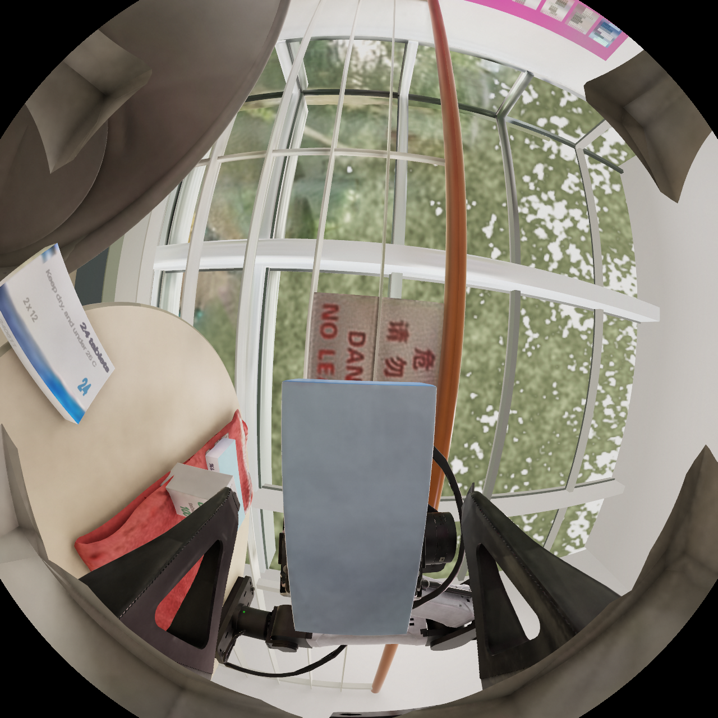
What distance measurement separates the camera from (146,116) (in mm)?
322

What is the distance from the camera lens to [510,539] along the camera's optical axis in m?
0.062

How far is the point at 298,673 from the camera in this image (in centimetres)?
27.6

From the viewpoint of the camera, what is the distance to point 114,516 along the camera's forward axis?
0.536 ft

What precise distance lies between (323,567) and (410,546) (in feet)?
0.106

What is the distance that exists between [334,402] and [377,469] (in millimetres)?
26

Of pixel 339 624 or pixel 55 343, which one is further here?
pixel 55 343

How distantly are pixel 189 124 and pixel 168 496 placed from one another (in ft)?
2.231

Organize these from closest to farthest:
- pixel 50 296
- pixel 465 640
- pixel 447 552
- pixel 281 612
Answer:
pixel 50 296, pixel 447 552, pixel 465 640, pixel 281 612

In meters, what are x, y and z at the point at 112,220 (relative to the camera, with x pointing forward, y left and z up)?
(0.384, 0.493, 0.278)

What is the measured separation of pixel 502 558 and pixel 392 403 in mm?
58

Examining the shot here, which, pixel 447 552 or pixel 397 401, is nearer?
pixel 397 401

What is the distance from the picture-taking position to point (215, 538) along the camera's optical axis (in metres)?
0.072

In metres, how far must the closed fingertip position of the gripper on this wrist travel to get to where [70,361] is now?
0.198

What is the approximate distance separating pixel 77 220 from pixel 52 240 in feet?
0.210

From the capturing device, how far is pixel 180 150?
0.423m

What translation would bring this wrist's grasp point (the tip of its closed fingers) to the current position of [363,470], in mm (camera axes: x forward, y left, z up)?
(-6, -5, 17)

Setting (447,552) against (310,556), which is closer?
(310,556)

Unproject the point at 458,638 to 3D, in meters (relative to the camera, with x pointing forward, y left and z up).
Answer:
(0.274, -0.150, -0.423)

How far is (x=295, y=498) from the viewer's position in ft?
0.285

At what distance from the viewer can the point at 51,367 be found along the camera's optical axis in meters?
0.108

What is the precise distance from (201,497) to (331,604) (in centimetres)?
21.1

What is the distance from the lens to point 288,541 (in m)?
0.086

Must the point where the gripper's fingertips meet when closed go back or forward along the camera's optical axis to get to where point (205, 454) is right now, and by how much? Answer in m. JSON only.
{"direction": "forward", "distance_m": 0.239}

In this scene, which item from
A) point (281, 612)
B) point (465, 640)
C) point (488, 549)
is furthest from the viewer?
point (281, 612)

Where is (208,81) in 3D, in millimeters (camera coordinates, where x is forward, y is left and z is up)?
(340, 310, 571)

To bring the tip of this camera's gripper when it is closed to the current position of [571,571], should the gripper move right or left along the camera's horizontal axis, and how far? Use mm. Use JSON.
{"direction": "right", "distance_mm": 55}
